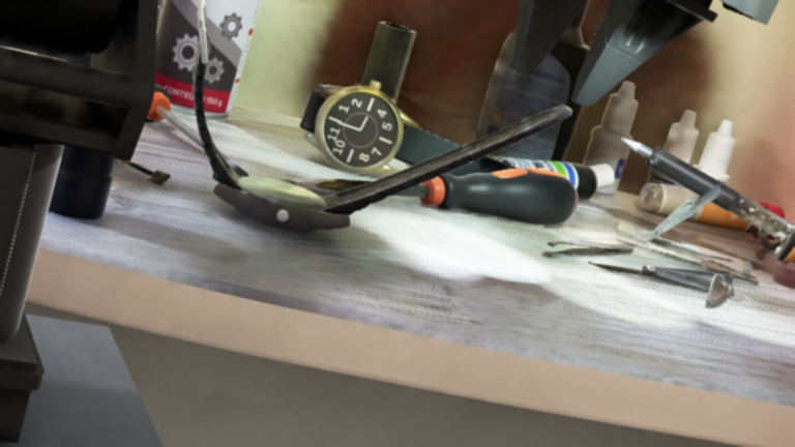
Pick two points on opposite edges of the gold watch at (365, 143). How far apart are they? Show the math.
True size ≈ 4.4 cm
Edge pixels: (345, 170), (396, 105)
Apparent size = √((396 - 345)² + (170 - 105)²) = 83 px
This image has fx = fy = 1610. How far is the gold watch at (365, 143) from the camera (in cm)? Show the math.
Distance from the camera = focal length · true size / apparent size = 1610 · 4.4 / 83 = 85.3 cm
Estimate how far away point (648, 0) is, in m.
0.800
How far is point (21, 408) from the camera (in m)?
0.409
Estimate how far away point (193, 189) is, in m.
0.716
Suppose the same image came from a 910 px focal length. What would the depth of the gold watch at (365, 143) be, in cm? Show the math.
Distance from the camera = focal length · true size / apparent size = 910 · 4.4 / 83 = 48.2 cm
